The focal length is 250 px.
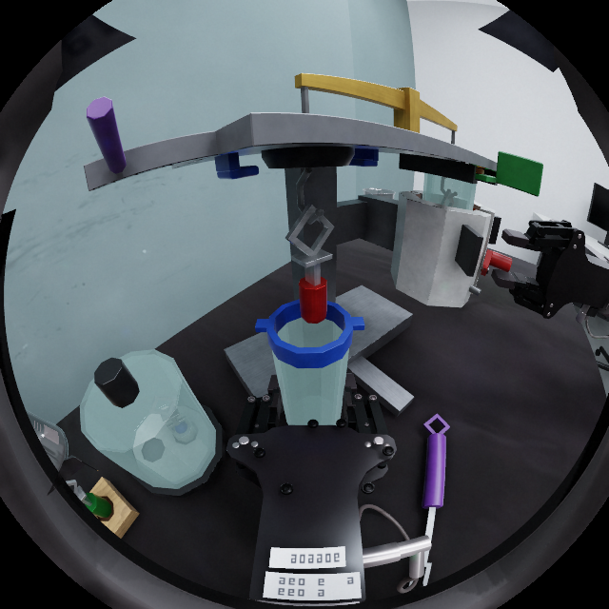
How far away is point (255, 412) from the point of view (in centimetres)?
15.4

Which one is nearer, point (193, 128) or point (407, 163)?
point (407, 163)

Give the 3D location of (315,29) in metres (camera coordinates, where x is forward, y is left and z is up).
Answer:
(0.513, -0.041, 1.027)

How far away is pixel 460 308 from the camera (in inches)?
13.50

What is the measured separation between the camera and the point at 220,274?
65.1 cm

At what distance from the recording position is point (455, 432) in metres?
0.18

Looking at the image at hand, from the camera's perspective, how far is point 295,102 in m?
0.62

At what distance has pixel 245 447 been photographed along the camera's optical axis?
0.372 ft

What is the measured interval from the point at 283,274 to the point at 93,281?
0.39m

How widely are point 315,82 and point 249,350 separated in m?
0.25

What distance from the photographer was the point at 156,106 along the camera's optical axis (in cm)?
33.0

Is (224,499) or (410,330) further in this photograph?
(410,330)

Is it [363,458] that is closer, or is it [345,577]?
[345,577]

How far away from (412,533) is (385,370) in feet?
0.57

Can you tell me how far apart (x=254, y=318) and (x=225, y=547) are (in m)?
0.29

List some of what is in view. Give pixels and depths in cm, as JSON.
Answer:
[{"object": "pale teal rounded vessel", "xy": [137, 389], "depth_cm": 13.7}, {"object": "grey stand", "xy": [420, 239], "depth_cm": 17.6}, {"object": "red weight", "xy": [308, 259], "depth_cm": 11.2}, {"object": "container", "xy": [197, 484], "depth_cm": 15.1}, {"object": "fork", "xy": [431, 503], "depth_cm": 12.5}]

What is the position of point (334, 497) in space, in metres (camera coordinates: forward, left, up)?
(0.087, -0.013, -0.086)

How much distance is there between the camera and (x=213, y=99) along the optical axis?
0.42 m
